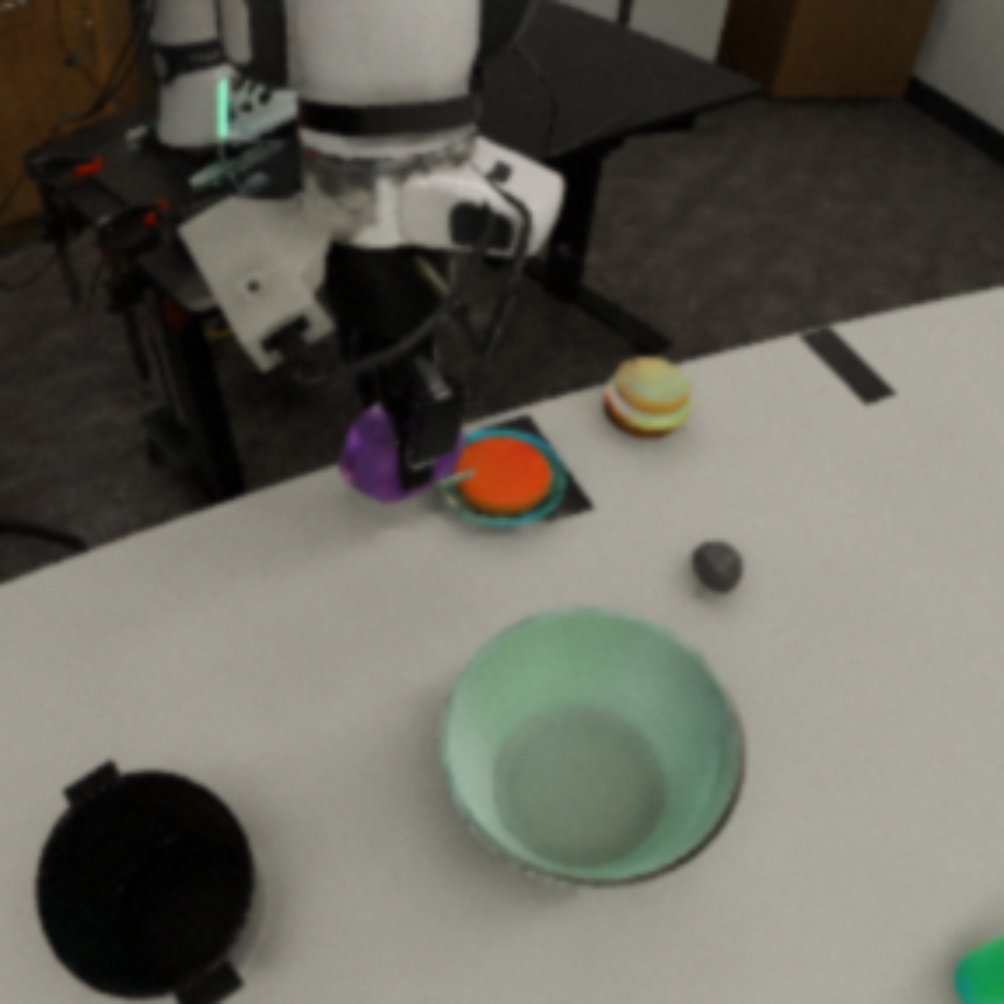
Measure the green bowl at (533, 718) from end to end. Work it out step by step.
Physical size: about 16.3 cm
Edge pixels: (440, 746), (745, 746)
Size in pixels = 745 - 440 = 305 px
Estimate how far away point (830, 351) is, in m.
0.780
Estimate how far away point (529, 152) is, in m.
1.041
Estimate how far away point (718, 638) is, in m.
0.561
